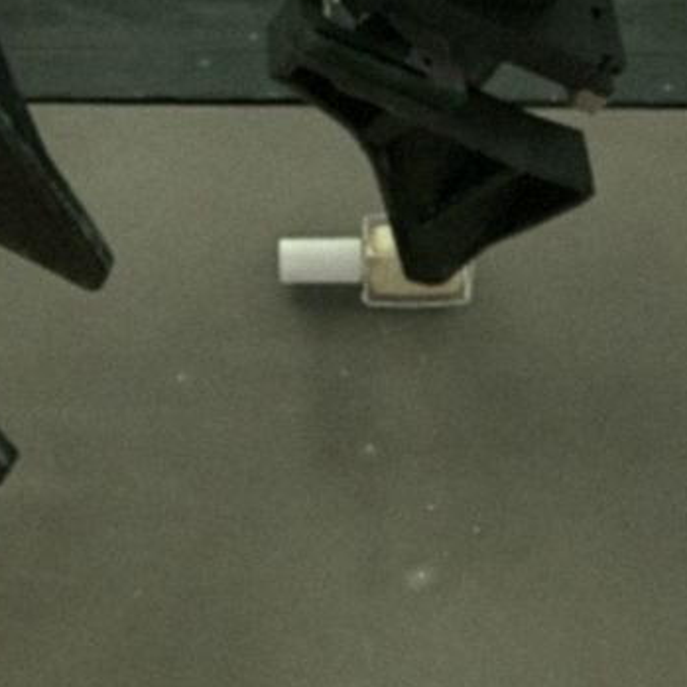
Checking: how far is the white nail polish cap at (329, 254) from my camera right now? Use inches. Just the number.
22.1
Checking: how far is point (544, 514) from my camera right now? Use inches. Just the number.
20.7
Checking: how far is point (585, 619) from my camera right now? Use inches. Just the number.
19.9
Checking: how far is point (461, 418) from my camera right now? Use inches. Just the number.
21.6
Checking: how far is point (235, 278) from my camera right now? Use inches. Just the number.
22.9
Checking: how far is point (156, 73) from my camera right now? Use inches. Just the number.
25.3
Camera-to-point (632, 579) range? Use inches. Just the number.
20.2
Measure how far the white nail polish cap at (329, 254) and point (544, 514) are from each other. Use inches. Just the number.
4.5
